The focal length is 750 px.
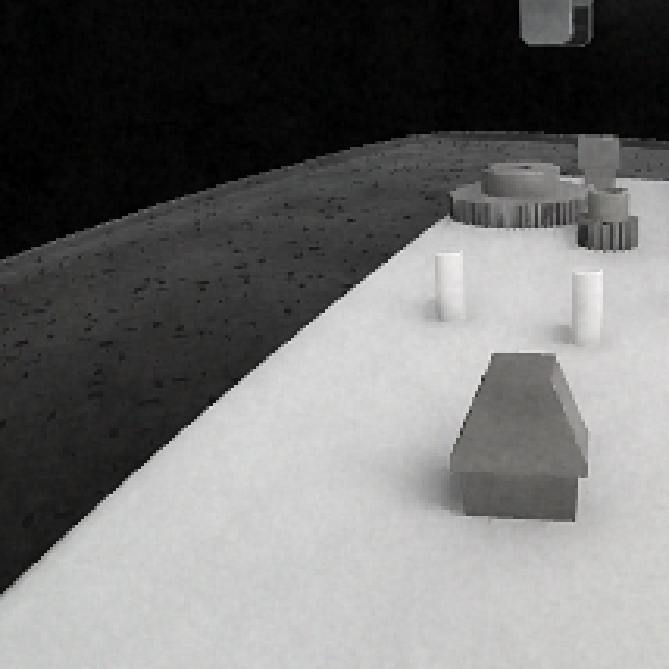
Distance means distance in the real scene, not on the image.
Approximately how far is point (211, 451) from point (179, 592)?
0.141 ft

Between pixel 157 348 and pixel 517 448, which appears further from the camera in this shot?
pixel 157 348

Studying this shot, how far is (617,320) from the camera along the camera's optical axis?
0.619 feet

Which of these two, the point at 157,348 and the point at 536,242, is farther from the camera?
the point at 536,242

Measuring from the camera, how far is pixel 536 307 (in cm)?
20.3

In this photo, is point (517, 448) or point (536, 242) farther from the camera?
point (536, 242)

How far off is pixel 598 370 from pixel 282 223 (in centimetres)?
23.0

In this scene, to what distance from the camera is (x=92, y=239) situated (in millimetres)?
381

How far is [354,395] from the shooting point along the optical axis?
16.4cm

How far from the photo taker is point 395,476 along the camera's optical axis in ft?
0.430

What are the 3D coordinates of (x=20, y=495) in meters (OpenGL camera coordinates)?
(-0.070, -0.034, -0.153)

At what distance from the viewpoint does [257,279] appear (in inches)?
11.16

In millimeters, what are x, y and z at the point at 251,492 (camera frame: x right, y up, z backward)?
(-15, -28, -132)

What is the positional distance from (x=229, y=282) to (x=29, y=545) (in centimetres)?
16.1

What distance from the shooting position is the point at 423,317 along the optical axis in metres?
0.205

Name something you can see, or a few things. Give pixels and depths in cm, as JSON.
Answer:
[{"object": "large grey gear", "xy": [498, 201], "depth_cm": 29.4}, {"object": "small grey gear", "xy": [617, 232], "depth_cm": 24.8}, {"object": "grey small upright block", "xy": [511, 473], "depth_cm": 11.0}]

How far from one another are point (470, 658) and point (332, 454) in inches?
2.32

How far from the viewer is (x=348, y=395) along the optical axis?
6.47 inches
